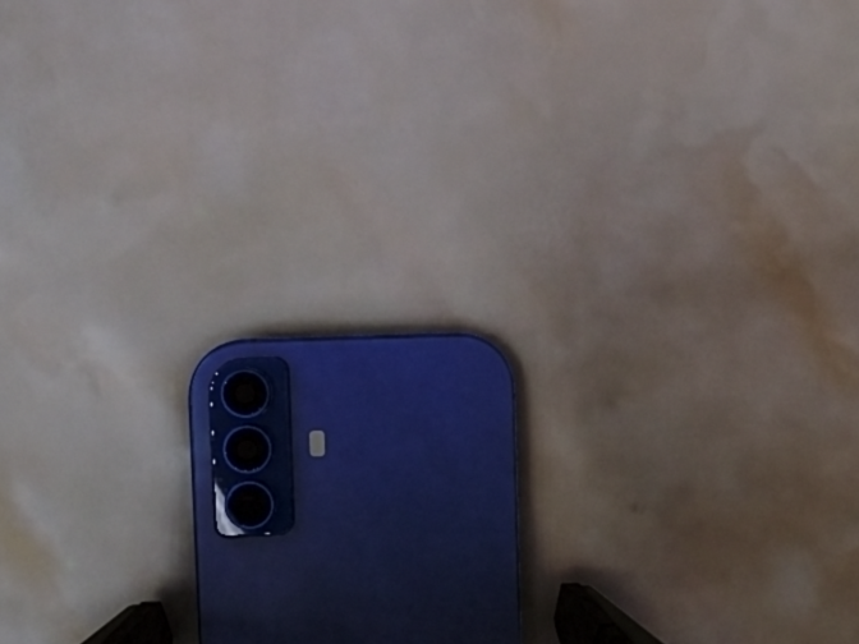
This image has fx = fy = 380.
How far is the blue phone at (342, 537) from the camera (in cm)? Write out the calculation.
Actual span ≈ 7.1 cm
Opposite edges: (194, 541), (518, 533)
Apparent span = √((518 - 194)² + (541 - 533)²) = 324 px
Distance = focal length · actual span / apparent span = 380 · 7.1 / 324 = 8.3 cm
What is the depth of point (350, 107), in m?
0.090
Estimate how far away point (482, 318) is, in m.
0.092
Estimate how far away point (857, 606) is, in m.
0.097
